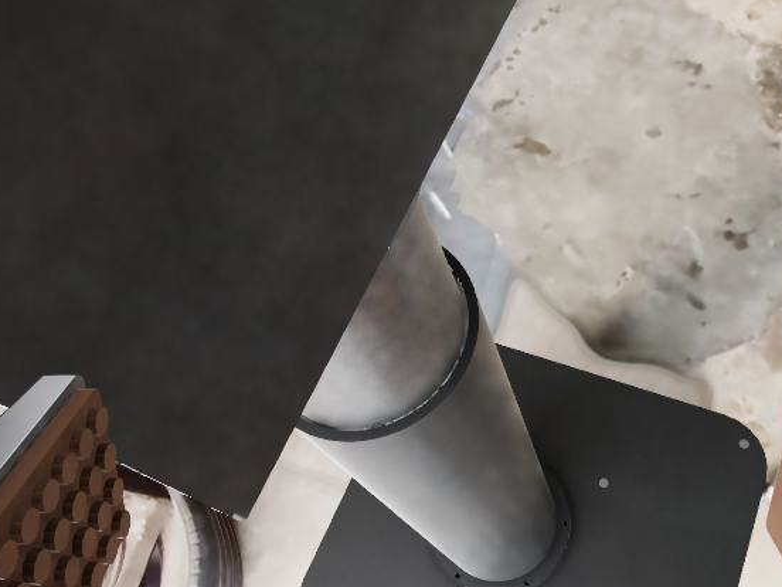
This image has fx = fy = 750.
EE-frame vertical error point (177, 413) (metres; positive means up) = -0.071
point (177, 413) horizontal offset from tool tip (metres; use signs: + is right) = -0.076
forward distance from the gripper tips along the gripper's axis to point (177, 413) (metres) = 0.099
